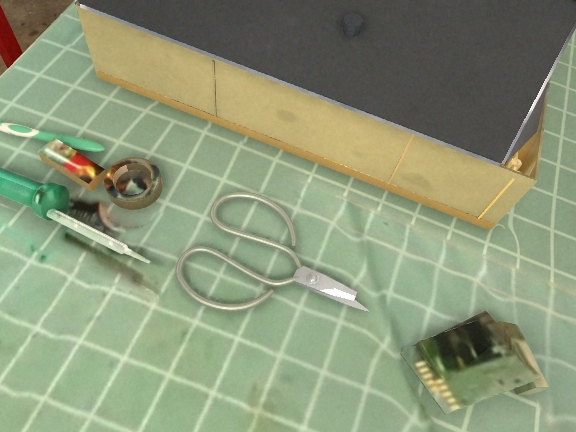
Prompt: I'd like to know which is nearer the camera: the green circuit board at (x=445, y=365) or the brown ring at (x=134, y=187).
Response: the green circuit board

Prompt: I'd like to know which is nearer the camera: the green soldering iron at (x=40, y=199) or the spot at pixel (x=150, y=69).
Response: the green soldering iron at (x=40, y=199)

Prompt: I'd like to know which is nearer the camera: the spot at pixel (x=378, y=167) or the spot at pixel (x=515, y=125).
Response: the spot at pixel (x=515, y=125)

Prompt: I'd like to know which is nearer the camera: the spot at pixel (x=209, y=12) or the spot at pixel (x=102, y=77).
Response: the spot at pixel (x=209, y=12)

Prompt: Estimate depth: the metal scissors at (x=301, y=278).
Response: about 19.2 inches

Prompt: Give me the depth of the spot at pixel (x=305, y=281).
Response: about 19.2 inches

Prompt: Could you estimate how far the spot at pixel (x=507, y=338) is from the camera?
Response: about 17.8 inches

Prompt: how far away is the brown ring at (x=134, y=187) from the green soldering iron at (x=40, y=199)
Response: about 3.6 inches

